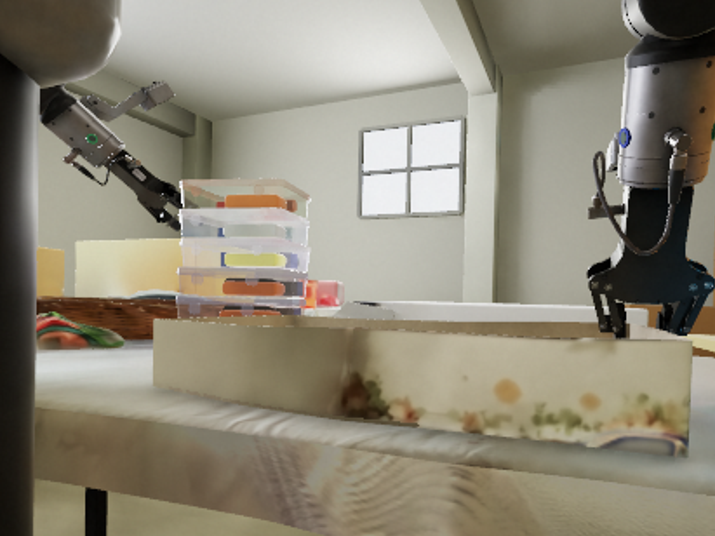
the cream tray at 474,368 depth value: 10.8 inches
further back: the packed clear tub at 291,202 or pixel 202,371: The packed clear tub at 291,202
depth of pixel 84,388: 16.6 inches
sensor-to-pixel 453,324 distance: 19.0 inches
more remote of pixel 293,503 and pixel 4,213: Pixel 293,503
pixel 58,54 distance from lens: 9.8 inches
